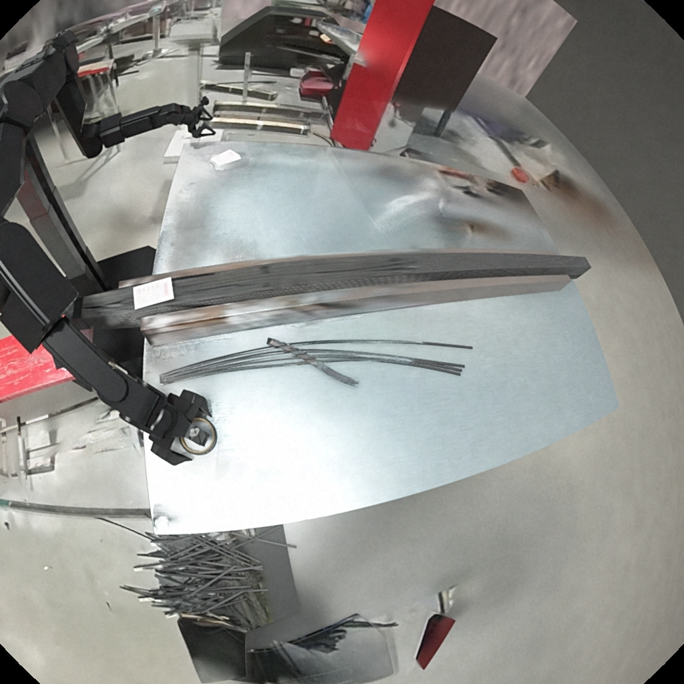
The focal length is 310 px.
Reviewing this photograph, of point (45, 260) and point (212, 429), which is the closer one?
point (45, 260)

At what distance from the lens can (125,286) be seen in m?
0.58

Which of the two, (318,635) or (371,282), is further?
(318,635)

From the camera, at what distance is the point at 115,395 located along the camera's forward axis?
37.7 cm

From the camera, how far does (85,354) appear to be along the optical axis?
13.49 inches

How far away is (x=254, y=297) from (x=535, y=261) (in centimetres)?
100.0

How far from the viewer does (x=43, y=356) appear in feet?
1.81

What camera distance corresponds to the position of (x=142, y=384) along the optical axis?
0.44 m

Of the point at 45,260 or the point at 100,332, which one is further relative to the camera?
the point at 100,332

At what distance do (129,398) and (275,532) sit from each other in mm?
1121

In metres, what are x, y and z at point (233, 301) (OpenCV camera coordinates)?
(-0.240, -0.089, 0.664)

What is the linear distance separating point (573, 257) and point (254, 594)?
2.12 m

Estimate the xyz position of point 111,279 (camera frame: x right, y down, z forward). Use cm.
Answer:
(-113.0, -30.6, 123.0)

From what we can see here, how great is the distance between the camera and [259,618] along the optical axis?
1013 millimetres

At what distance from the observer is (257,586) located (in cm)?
108.6

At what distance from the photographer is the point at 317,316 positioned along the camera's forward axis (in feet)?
2.52

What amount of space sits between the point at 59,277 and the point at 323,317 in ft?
1.94
